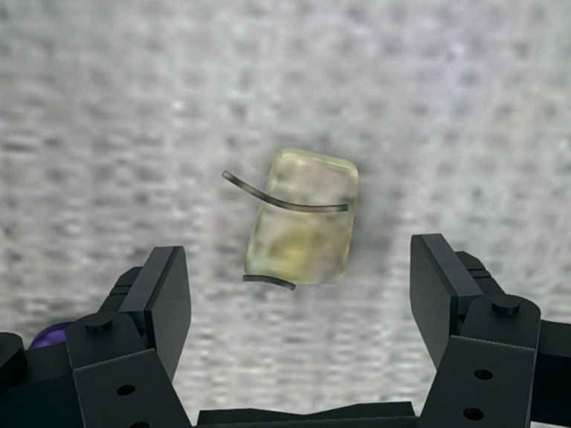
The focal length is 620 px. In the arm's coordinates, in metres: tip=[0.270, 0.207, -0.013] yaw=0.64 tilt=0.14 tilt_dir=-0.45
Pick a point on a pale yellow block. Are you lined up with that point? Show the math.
Pale yellow block: at (325, 202)
Where the gripper would land: (295, 258)
Offset right in the image ≈ 0.008 m
Offset up in the image ≈ 0.016 m
Image right, in the arm's axes = (cos(yaw), sin(yaw)) = (cos(0.64), sin(0.64)) = (0.802, 0.597)
Image up, in the arm's axes = (-sin(yaw), cos(yaw)) = (-0.597, 0.802)
Move = offset right · image right + offset up · image up = 0.008 · (0.802, 0.597) + 0.016 · (-0.597, 0.802) = (-0.003, 0.018) m
New position = tip + move = (0.270, 0.207) + (-0.003, 0.018) = (0.267, 0.225) m
Distance to move = √((-0.003)² + 0.018²) = 0.018 m
Lined up (within 0.02 m)? 0.018 < 0.02, so yes
